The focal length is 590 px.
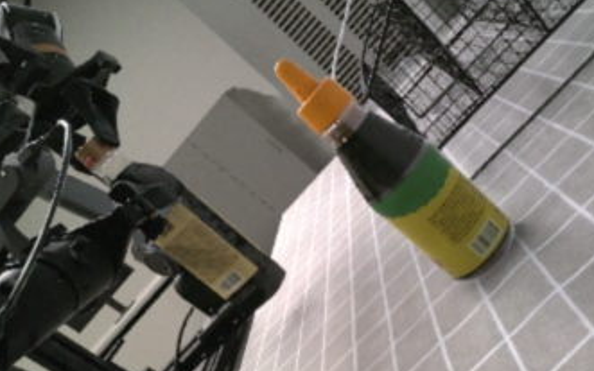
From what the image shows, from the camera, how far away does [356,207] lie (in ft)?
2.610

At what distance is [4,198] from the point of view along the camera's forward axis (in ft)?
1.648

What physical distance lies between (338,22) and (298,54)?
112 mm

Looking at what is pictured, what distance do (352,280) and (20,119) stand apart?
0.609 meters

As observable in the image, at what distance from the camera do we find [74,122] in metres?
0.698

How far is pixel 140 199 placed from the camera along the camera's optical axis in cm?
53.7

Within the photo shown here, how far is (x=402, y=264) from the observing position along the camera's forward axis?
50.0 centimetres

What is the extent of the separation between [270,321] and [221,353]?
23.9 cm

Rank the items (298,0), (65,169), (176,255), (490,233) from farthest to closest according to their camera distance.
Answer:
(298,0), (176,255), (65,169), (490,233)

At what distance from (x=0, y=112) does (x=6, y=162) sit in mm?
433

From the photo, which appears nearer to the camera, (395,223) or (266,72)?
(395,223)

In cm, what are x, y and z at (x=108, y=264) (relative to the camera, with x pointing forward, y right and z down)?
(53.9, -15.8, 7.0)

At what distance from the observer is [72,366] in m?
0.724

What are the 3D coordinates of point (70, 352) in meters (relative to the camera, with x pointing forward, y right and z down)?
(0.737, -0.262, 0.200)

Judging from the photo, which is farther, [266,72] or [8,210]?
[266,72]

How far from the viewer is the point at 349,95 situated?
356mm

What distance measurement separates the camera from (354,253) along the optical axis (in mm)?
646
